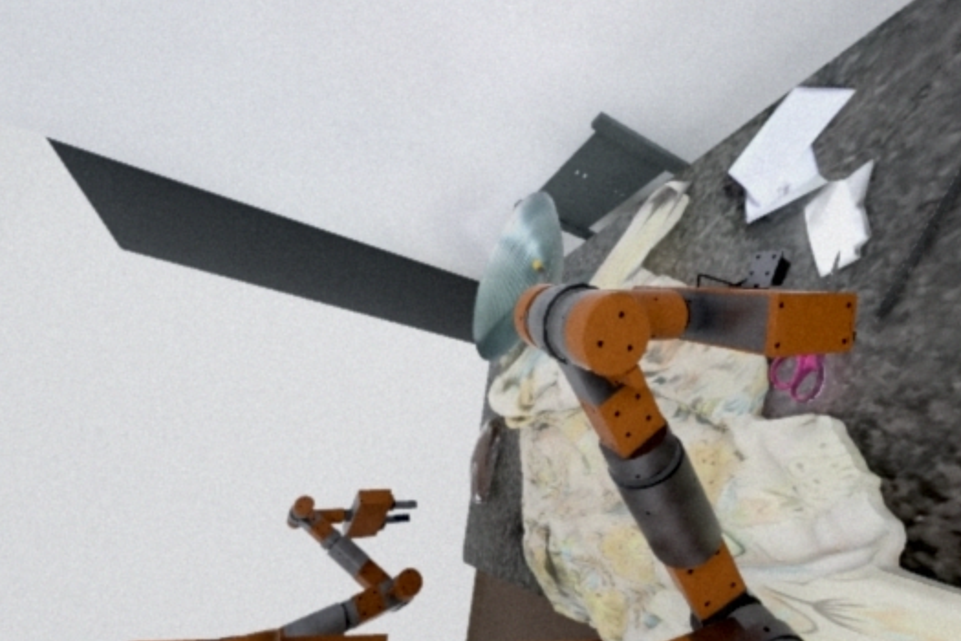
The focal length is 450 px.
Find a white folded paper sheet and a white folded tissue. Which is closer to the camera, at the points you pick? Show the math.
White folded paper sheet: pixel (800, 174), depth ≈ 63.7 cm
White folded tissue: pixel (833, 231), depth ≈ 56.8 cm
Depths: 56.8 < 63.7
Closer to the camera: white folded tissue
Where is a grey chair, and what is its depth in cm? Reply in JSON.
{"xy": [623, 151], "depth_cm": 101.4}
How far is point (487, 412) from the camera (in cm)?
140.0
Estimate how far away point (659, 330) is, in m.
0.337
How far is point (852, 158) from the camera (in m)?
0.578
